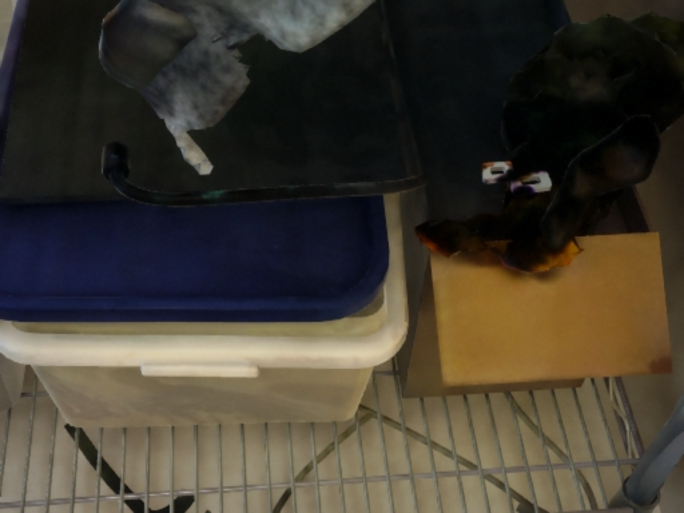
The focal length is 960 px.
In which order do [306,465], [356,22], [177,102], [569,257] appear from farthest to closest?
1. [306,465]
2. [356,22]
3. [569,257]
4. [177,102]

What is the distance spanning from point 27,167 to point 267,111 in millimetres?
189

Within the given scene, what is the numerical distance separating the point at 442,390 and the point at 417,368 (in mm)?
50

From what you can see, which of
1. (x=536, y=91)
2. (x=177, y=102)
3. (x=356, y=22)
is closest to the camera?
(x=177, y=102)

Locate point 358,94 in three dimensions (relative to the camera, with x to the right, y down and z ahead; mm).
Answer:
(14, -132, 777)

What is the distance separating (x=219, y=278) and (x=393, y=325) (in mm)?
130

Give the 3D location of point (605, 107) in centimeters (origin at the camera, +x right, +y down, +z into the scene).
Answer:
(20.3, -11.4, 73.4)

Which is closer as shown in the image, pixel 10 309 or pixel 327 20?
pixel 327 20

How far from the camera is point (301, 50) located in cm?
32.6

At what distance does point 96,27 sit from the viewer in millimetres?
816

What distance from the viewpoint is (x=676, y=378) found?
87.6cm

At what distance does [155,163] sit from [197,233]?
68 millimetres

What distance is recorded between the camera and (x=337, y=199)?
725 millimetres

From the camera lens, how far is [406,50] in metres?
0.860

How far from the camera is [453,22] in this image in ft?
2.907

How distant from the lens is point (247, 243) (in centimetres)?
69.4

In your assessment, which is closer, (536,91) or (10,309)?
(10,309)

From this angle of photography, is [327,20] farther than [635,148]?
No

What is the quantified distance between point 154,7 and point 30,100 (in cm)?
46.5

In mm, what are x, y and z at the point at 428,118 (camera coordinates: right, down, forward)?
(73, -117, 805)

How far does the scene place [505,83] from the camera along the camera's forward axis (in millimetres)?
837

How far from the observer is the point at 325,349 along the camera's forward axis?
68.1 centimetres

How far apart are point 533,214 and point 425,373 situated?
0.209 meters
